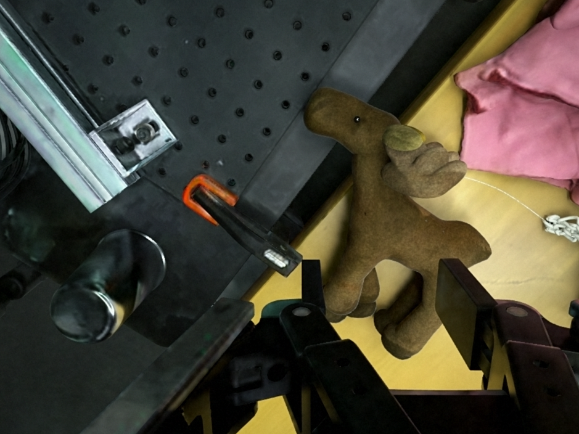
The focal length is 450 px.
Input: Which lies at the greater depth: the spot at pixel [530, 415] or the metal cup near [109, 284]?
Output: metal cup near [109, 284]
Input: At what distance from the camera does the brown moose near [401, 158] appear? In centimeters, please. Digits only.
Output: 31
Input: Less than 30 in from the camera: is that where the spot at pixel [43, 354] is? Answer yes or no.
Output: No
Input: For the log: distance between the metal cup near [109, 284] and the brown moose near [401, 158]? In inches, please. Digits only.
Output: 9
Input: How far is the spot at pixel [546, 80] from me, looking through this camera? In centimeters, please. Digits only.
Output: 30
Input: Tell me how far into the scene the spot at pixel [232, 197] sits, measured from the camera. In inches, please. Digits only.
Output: 14
